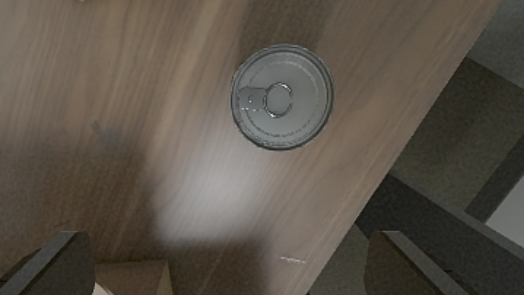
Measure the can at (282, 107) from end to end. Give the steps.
True size ≈ 6.6 cm
Endpoints: (282, 43), (282, 151)
Size in pixels = 151 − 43 = 108 px
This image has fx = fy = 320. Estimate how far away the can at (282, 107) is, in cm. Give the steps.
Distance = focal length × true size ÷ size in pixels = 320 × 6.6 ÷ 108 = 19.6 cm
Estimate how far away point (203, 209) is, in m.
0.33
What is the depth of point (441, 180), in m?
1.23
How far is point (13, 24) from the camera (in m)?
0.28
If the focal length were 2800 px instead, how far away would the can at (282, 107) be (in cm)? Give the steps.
Distance = focal length × true size ÷ size in pixels = 2800 × 6.6 ÷ 108 = 171.1 cm
